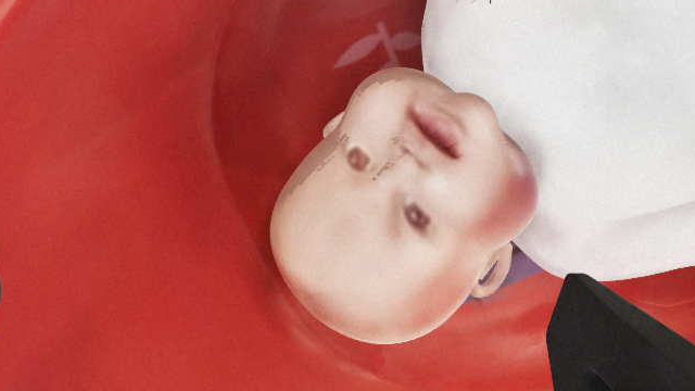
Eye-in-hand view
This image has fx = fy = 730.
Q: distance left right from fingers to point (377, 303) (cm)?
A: Right: 3.7cm.
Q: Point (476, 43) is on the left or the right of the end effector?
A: Right.
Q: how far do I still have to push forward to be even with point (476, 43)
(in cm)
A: ~22.9cm.
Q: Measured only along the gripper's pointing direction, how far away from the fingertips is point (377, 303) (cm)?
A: ~16.1cm.
